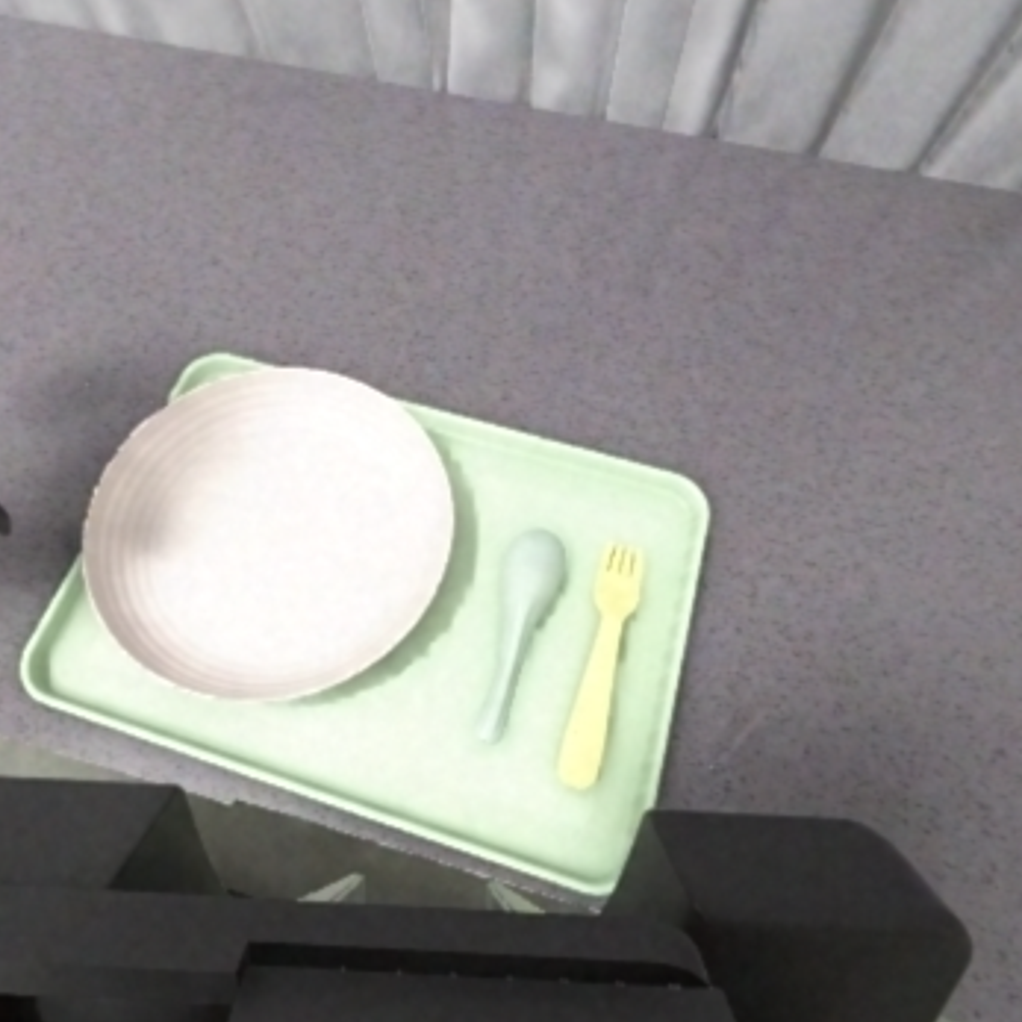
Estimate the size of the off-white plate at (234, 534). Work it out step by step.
Real size ≈ 22.3 cm
Opposite edges: (138, 665), (397, 406)
Size in the image = √((397 - 138)² + (665 - 406)²) = 366 px
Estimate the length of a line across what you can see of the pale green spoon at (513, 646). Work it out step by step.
Real size ≈ 13.7 cm
Opposite edges: (490, 742), (543, 527)
Size in the image = √((543 - 490)² + (742 - 527)²) = 221 px
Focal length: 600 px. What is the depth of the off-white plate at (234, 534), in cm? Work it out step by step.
Depth = focal length · real size / size in the image = 600 · 22.3 / 366 = 36.6 cm
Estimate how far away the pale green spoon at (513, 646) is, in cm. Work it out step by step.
Depth = focal length · real size / size in the image = 600 · 13.7 / 221 = 37.2 cm
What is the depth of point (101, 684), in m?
0.356
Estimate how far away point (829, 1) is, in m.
0.430
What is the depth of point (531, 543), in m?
0.368
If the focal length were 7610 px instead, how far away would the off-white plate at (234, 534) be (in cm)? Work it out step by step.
Depth = focal length · real size / size in the image = 7610 · 22.3 / 366 = 463.7 cm
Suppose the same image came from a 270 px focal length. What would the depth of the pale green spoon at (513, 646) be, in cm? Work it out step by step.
Depth = focal length · real size / size in the image = 270 · 13.7 / 221 = 16.7 cm
